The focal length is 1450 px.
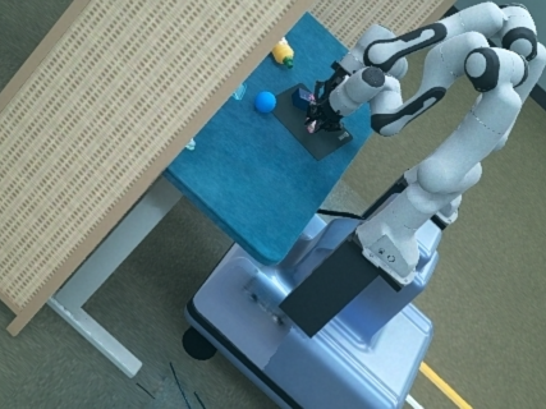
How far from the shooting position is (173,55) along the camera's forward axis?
12.140 feet

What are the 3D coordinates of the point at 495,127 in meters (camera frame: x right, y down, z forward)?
(0.609, -0.212, 3.966)

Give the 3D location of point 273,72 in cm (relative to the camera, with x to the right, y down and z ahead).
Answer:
(0.0, -42.0, 460.4)

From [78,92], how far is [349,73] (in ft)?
3.157

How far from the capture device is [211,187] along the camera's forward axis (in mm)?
3935

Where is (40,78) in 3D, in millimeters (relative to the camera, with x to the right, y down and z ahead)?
(-622, -337, 3875)

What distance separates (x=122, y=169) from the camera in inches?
152.49

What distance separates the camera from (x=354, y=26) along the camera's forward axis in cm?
529.6

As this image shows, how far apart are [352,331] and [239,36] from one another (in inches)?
51.00

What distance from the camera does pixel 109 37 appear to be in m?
3.754

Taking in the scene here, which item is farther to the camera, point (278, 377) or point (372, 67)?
point (278, 377)

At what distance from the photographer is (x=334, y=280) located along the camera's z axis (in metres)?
4.281

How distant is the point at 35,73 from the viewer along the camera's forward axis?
3876 mm

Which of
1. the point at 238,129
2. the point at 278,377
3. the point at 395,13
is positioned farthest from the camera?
the point at 395,13

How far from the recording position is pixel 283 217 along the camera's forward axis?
4.067 metres

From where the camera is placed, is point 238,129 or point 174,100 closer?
point 174,100

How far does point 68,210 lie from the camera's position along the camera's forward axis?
3.983 metres

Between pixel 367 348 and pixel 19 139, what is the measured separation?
1323mm

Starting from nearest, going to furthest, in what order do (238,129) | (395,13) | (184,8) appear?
(184,8) < (238,129) < (395,13)

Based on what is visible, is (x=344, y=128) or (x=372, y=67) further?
(x=344, y=128)

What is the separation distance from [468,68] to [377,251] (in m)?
0.613

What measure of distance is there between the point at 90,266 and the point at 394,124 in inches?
38.83

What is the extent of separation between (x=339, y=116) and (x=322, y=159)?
19.2cm
